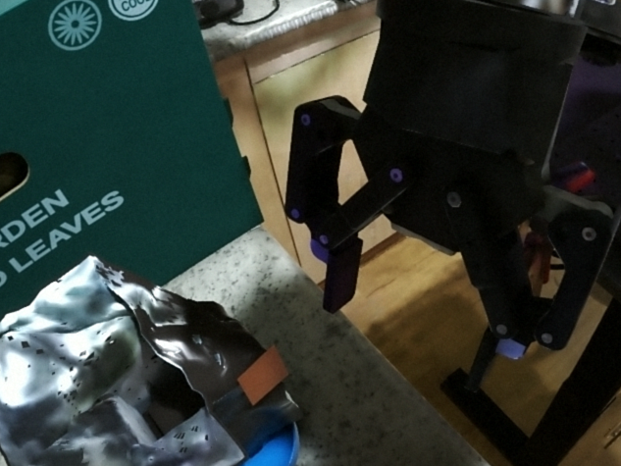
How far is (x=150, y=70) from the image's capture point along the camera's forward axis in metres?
0.35

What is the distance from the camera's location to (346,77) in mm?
1011

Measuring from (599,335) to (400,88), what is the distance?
1.800 ft

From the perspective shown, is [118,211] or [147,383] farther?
[118,211]

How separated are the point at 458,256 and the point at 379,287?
26.7 centimetres

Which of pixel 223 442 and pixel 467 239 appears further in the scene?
pixel 223 442

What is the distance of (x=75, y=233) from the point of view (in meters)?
0.38

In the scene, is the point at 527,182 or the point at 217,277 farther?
the point at 217,277

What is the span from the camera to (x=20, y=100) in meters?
0.30

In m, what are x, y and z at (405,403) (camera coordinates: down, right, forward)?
(0.127, 0.069, 0.360)

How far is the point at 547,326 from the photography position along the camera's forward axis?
0.582 ft

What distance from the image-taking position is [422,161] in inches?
7.52

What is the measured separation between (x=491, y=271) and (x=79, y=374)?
0.21 m

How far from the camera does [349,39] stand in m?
0.96

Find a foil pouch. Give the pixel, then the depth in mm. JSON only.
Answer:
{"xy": [180, 380], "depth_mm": 315}

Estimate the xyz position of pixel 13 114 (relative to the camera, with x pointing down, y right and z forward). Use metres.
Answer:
(-0.081, -0.201, 0.300)

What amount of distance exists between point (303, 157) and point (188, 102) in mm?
192

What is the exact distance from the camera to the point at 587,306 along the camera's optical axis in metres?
1.31
